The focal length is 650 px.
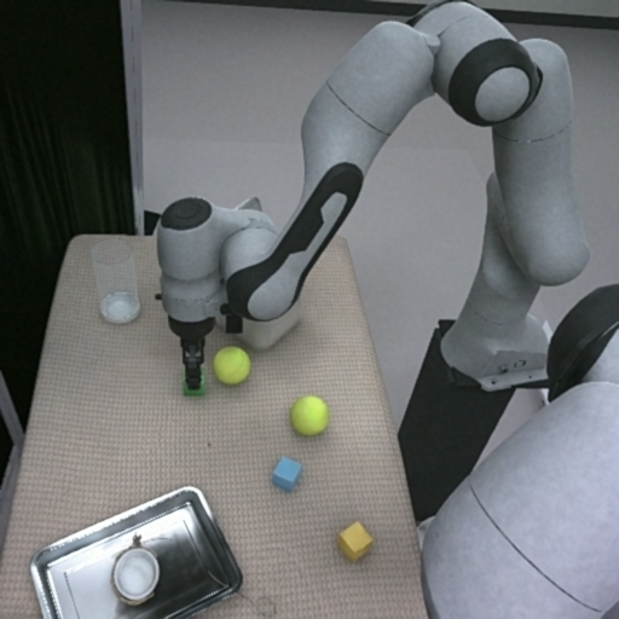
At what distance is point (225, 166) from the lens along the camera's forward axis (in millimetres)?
2839

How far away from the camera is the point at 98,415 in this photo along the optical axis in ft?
3.635

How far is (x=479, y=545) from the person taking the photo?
381mm

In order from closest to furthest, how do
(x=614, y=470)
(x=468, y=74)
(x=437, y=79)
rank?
(x=614, y=470), (x=468, y=74), (x=437, y=79)

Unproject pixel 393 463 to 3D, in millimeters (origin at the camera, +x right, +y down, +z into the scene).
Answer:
(142, 261, 1100)

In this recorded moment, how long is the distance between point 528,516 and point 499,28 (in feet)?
2.035

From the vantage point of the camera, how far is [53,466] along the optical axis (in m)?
1.034

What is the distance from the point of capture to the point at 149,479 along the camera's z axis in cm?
103.5

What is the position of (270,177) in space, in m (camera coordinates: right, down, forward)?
(-0.170, -0.573, 2.816)

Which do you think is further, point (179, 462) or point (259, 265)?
point (179, 462)

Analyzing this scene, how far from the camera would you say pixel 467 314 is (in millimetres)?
1199

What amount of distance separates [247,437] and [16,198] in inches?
28.76

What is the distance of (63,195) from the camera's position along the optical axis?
149.0 cm

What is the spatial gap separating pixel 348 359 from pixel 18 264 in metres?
0.784

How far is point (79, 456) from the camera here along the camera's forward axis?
1050mm

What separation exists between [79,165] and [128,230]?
308mm

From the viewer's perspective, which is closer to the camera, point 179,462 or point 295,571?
point 295,571
